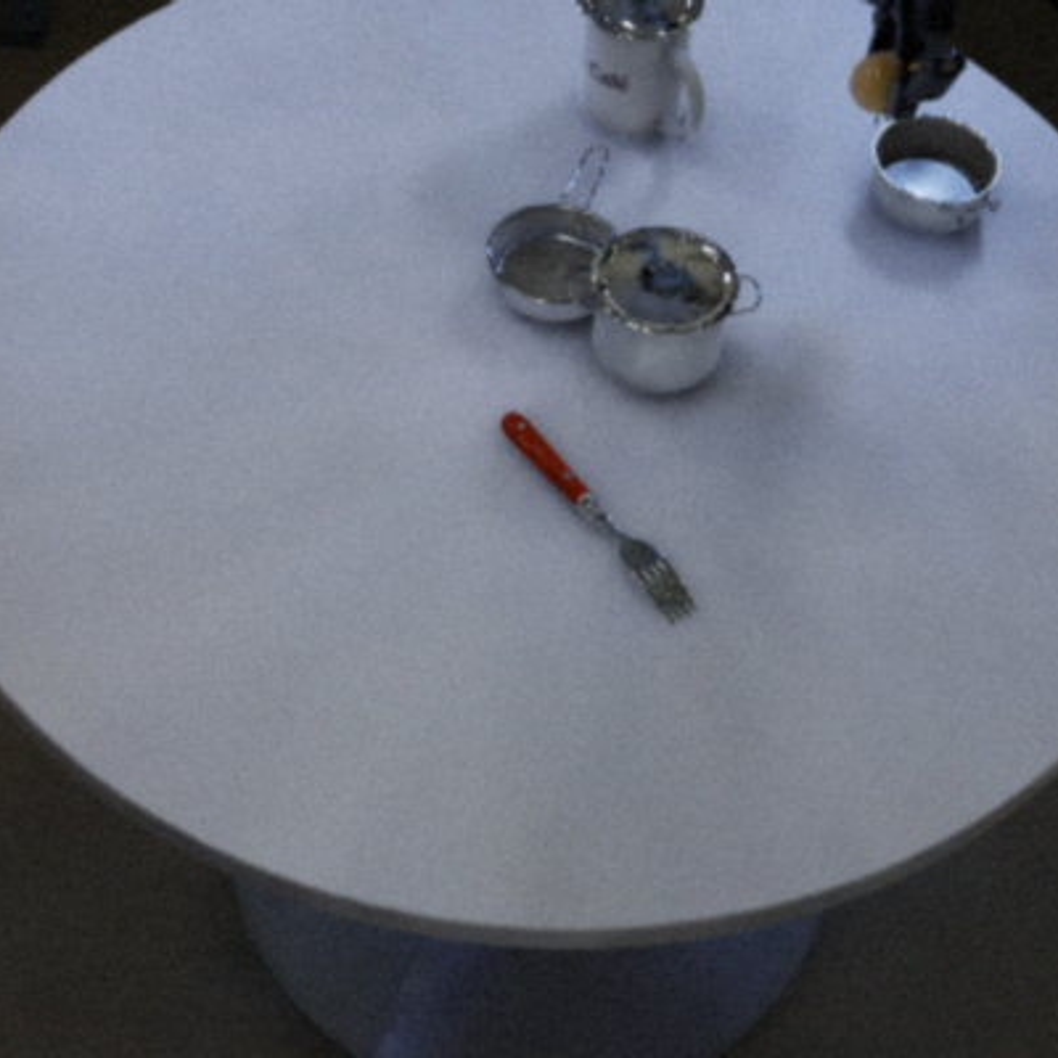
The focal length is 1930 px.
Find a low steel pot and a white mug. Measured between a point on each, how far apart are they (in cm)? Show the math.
Low steel pot: pixel (927, 154), depth ≈ 150.7 cm
White mug: pixel (633, 104), depth ≈ 145.8 cm
Difference in the image plane ≈ 23.0 cm
Depth difference = 150.7 - 145.8 = 4.9 cm
Total distance = sqrt(difference in the image plane^2 + depth difference^2) = sqrt(23.0^2 + 4.9^2) = 23.5 cm
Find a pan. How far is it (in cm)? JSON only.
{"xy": [535, 260], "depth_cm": 139.9}
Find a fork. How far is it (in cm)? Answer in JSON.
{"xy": [633, 554], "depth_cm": 124.0}
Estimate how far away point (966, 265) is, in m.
1.443
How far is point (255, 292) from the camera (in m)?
1.354
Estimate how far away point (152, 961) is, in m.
1.820
